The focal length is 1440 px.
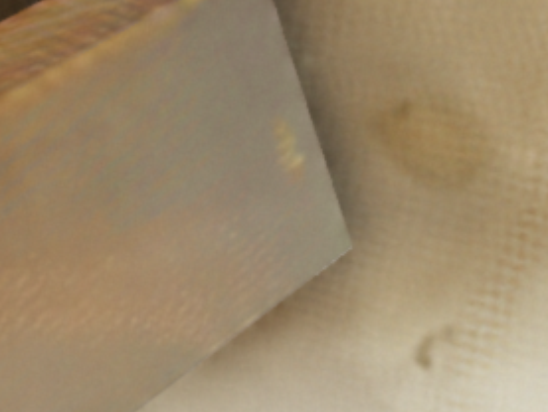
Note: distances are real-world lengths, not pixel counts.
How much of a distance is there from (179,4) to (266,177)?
0.115ft

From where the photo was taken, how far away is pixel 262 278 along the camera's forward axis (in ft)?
0.824

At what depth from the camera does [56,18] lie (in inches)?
9.14

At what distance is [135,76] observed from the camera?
0.753 ft

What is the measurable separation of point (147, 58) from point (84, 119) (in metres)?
0.016

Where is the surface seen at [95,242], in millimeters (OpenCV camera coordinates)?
(-28, 6, 226)

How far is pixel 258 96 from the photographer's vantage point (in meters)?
0.248

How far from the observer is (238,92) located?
0.244 meters

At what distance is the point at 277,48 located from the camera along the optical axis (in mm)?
250

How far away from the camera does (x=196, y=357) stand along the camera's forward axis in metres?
0.242

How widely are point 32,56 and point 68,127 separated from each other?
0.042 ft

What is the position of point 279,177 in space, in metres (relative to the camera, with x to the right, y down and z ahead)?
(0.001, -0.005, 0.252)

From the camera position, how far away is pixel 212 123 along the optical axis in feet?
0.791

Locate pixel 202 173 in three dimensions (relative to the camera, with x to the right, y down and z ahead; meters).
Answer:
(-0.012, -0.005, 0.240)

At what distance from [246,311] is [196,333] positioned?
11mm

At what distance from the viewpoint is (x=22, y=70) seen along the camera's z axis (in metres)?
0.219
